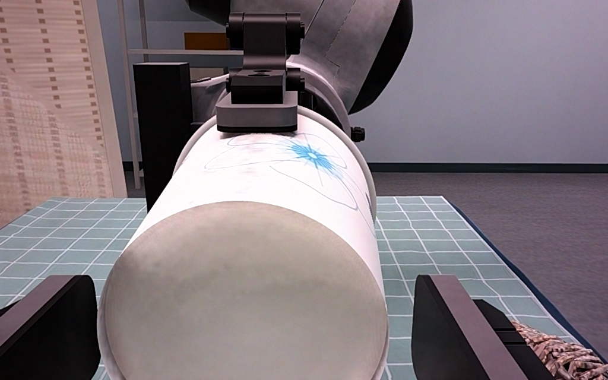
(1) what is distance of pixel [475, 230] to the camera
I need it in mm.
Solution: 723
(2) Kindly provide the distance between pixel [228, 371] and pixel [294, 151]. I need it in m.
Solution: 0.052
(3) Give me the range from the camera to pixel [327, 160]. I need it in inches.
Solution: 4.9
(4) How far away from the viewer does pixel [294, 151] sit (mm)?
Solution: 117
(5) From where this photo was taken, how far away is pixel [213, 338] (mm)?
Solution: 96
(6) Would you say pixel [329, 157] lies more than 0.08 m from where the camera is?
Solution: yes
